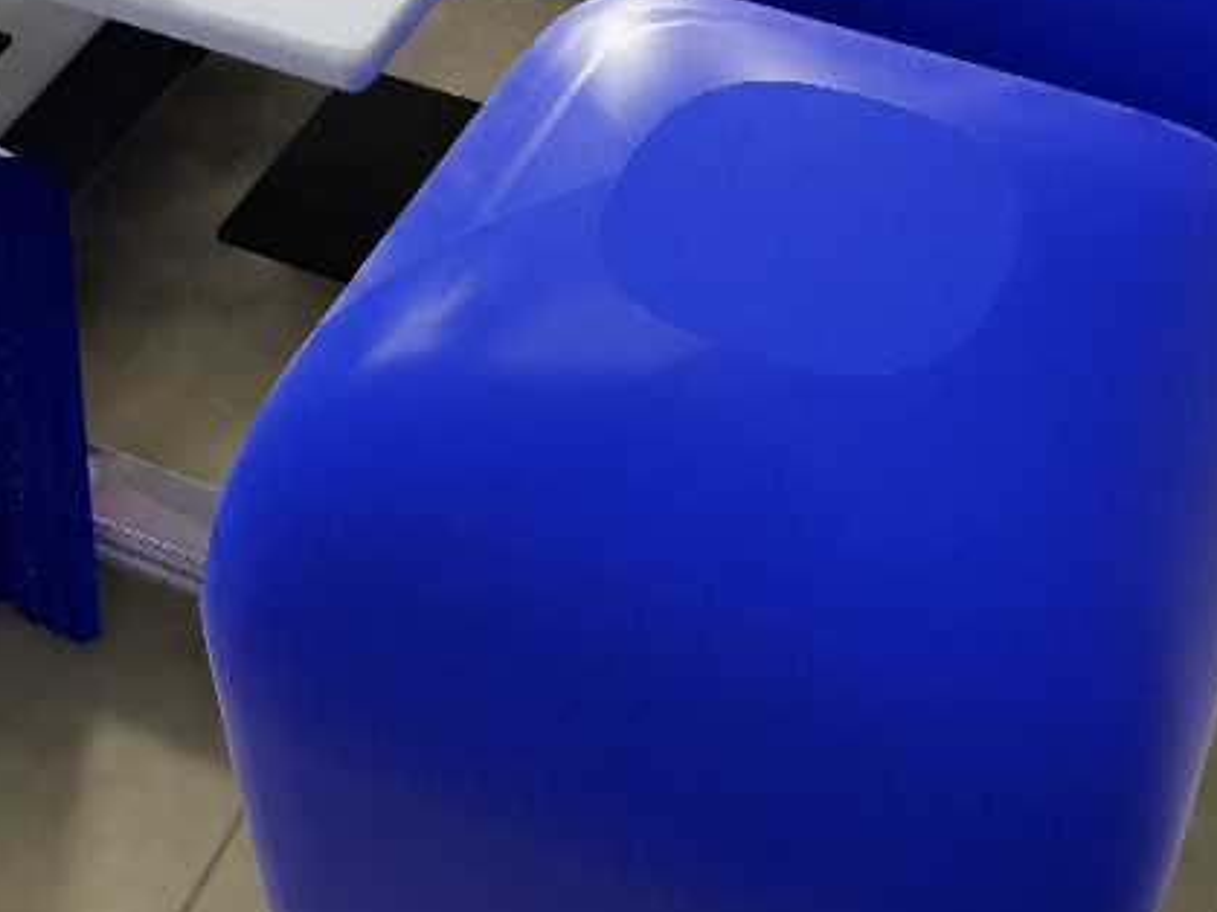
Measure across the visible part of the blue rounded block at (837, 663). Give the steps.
Physical span ~ 48.1 cm
Edge pixels: (221, 489), (1201, 766)
Apparent span = sqrt((1201 - 221)**2 + (766 - 489)**2) = 1018 px
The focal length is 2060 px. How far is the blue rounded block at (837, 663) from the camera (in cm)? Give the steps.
Depth = focal length * physical span / apparent span = 2060 * 48.1 / 1018 = 97.3 cm
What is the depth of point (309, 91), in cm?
243.3
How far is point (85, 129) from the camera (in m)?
2.133
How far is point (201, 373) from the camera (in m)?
2.120
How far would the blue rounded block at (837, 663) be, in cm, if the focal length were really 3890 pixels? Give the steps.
Depth = focal length * physical span / apparent span = 3890 * 48.1 / 1018 = 183.8 cm
